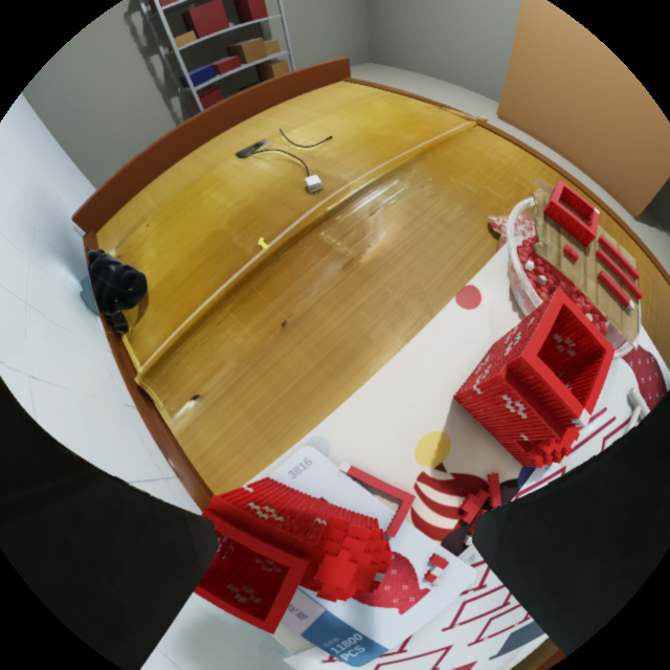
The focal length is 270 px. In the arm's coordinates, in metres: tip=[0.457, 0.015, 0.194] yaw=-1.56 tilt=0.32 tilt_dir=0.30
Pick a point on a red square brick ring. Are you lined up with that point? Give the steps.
Red square brick ring: at (557, 211)
Spot straight below the gripper: (356, 470)
Error right in the image ≈ 0.196 m
Error up in the image ≈ 0.196 m
Image right, in the arm's axes = (cos(yaw), sin(yaw)) = (cos(-1.56), sin(-1.56)) = (0.011, -1.000)
Image up, in the arm's axes = (-sin(yaw), cos(yaw)) = (1.000, 0.011)
Move = error right · image right + error up · image up = 0.196 · (0.011, -1.000) + 0.196 · (1.000, 0.011) = (0.198, -0.194) m
Goal = tip + move = (0.457, 0.015) + (0.198, -0.194) = (0.655, -0.179) m
Length of the move = √(0.198² + (-0.194)²) = 0.277 m
Lined up (within 0.02 m)? 0.277 ≥ 0.02, so no
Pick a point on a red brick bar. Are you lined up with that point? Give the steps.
Red brick bar: at (629, 305)
Spot straight below the gripper: (356, 470)
Error right in the image ≈ 0.256 m
Error up in the image ≈ 0.103 m
Image right, in the arm's axes = (cos(yaw), sin(yaw)) = (cos(-1.56), sin(-1.56)) = (0.011, -1.000)
Image up, in the arm's axes = (-sin(yaw), cos(yaw)) = (1.000, 0.011)
Move = error right · image right + error up · image up = 0.256 · (0.011, -1.000) + 0.103 · (1.000, 0.011) = (0.106, -0.255) m
Goal = tip + move = (0.457, 0.015) + (0.106, -0.255) = (0.563, -0.240) m
Length of the move = √(0.106² + (-0.255)²) = 0.276 m
Lined up (within 0.02 m)? 0.276 ≥ 0.02, so no
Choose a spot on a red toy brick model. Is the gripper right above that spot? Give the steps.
Red toy brick model: at (274, 538)
Spot straight below the gripper: (356, 470)
Error right in the image ≈ -0.035 m
Error up in the image ≈ -0.025 m
Image right, in the arm's axes = (cos(yaw), sin(yaw)) = (cos(-1.56), sin(-1.56)) = (0.011, -1.000)
Image up, in the arm's axes = (-sin(yaw), cos(yaw)) = (1.000, 0.011)
Move = error right · image right + error up · image up = -0.035 · (0.011, -1.000) + (-0.025) · (1.000, 0.011) = (-0.025, 0.035) m
Goal = tip + move = (0.457, 0.015) + (-0.025, 0.035) = (0.432, 0.050) m
Length of the move = √((-0.025)² + 0.035²) = 0.043 m
Lined up (within 0.02 m)? 0.043 ≥ 0.02, so no
